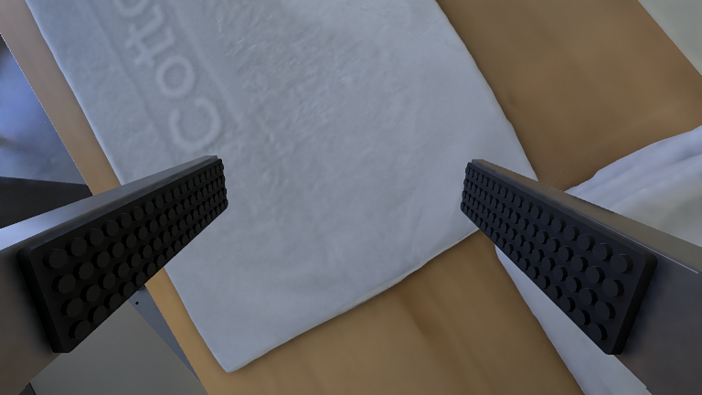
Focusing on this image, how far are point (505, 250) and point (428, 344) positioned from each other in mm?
231

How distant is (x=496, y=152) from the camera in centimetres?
26.9

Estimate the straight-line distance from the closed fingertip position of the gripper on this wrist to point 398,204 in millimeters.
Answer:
152

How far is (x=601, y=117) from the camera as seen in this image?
272 mm

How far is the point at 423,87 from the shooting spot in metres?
0.279

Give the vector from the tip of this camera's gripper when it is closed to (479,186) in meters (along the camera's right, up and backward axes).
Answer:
(0.048, -0.006, 0.028)

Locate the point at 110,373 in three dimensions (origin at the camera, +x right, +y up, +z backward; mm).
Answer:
(-919, -671, -1130)

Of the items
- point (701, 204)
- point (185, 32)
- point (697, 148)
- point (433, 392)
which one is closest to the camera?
point (701, 204)

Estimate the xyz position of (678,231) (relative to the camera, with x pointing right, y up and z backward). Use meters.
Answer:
(0.198, -0.021, -0.179)

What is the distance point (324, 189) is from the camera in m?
0.284

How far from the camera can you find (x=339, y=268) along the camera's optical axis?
279 millimetres

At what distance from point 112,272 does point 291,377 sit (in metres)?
0.281

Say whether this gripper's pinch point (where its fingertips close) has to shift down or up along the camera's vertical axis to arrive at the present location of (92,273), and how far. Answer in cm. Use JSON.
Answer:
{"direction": "down", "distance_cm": 2.5}

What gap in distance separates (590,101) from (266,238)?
330 mm

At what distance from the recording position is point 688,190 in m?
0.176

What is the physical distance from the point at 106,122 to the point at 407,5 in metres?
0.330

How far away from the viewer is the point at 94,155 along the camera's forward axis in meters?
0.324

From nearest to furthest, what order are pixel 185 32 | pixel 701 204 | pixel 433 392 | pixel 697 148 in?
1. pixel 701 204
2. pixel 697 148
3. pixel 433 392
4. pixel 185 32

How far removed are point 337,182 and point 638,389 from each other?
254 mm

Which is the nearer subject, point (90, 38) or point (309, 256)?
point (309, 256)

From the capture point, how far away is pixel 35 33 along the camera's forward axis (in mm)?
339

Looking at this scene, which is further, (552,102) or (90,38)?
(90,38)

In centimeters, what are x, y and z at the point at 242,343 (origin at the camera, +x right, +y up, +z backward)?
(-10.4, -14.1, -28.6)

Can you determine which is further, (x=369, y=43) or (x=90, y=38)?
(x=90, y=38)

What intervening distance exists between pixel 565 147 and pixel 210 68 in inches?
13.90

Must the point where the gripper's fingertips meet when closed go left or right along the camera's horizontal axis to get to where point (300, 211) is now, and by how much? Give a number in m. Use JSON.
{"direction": "left", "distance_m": 0.046}

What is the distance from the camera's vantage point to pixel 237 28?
301 mm
